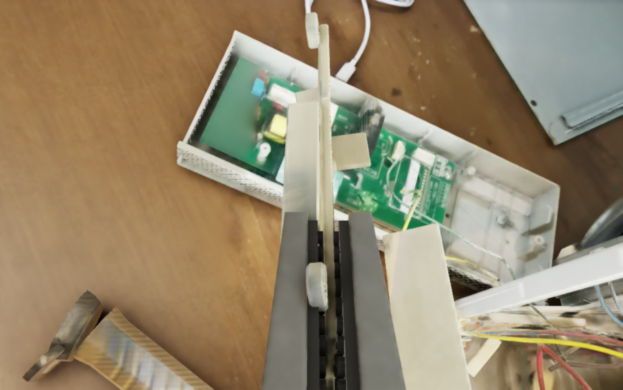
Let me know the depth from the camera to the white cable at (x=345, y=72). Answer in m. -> Roughly 0.432 m from the viewpoint.
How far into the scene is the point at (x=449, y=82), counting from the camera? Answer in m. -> Roughly 0.473 m from the viewpoint.
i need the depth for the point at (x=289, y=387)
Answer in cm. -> The camera is 8.3 cm from the point at (x=289, y=387).
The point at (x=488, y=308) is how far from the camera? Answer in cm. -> About 31.0 cm.
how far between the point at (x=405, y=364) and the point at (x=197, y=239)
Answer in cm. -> I'd say 21.2 cm.
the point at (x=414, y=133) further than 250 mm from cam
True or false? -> True
